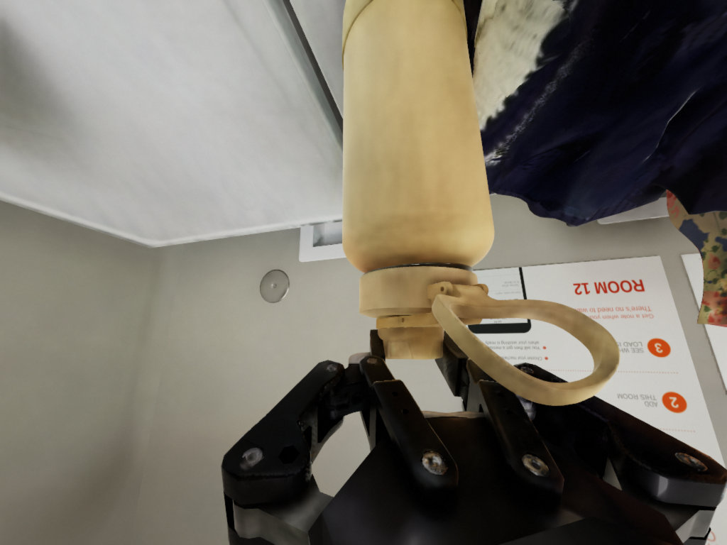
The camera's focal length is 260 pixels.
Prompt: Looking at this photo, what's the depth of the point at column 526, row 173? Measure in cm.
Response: 24.6 cm

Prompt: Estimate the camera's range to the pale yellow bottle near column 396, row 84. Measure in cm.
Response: 13.8 cm

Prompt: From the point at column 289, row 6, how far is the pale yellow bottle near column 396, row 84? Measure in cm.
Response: 22.0 cm

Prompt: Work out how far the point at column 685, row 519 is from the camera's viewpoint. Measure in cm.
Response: 6.4 cm

